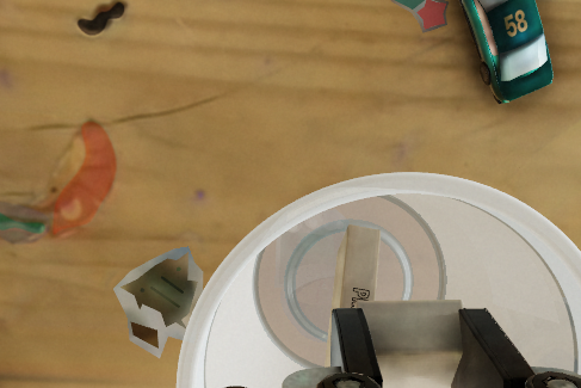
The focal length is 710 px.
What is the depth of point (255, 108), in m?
0.299
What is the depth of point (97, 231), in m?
0.310
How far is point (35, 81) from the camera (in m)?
0.296
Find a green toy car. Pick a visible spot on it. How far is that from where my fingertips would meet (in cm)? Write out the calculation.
Where the fingertips would meet: pixel (406, 345), depth ≈ 17.1 cm
Green toy car: pixel (517, 28), depth ≈ 27.5 cm
Forward = object depth - fingertip depth = 27.5 - 17.1 = 10.4 cm
Right of the fingertips ≈ 6.0 cm
Down from the fingertips ≈ -11.4 cm
Total distance = sqrt(forward^2 + right^2 + down^2) = sqrt(10.4^2 + 6.0^2 + (-11.4)^2) = 16.6 cm
